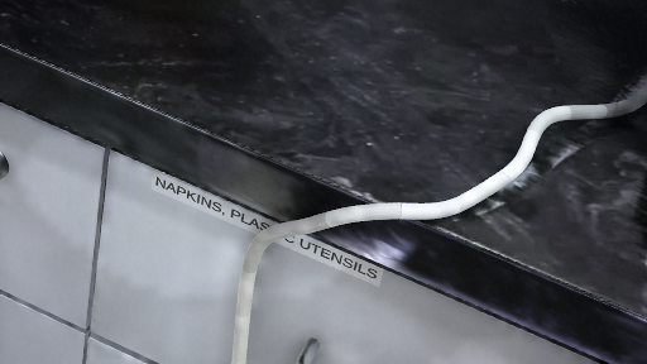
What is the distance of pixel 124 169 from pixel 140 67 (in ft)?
0.202

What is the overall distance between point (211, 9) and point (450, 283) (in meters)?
0.226

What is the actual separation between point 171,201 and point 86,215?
6.6 cm

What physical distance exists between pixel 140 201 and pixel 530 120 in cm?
23.1

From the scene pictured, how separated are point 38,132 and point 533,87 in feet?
0.969

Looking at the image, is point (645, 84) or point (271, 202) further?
point (645, 84)

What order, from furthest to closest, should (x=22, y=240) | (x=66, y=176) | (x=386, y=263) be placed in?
(x=22, y=240), (x=66, y=176), (x=386, y=263)

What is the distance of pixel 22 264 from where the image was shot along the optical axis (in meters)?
0.792

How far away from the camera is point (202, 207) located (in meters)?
0.699

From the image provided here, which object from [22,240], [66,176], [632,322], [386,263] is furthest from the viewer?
[22,240]

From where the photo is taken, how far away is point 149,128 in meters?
0.670

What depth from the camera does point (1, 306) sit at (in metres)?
0.824

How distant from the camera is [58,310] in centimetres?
80.3

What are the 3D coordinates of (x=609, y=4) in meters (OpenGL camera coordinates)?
(0.195, 0.121, -0.842)

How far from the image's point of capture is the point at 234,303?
0.735 metres

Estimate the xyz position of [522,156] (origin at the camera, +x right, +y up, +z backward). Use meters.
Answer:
(0.107, 0.014, -0.664)

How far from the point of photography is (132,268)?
75.2 cm

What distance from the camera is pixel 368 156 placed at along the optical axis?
66.7 centimetres

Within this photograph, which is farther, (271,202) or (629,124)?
(629,124)

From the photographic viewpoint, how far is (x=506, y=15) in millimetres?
804

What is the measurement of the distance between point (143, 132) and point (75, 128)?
45 mm

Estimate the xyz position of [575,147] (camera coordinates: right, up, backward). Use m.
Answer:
(0.145, 0.020, -0.710)
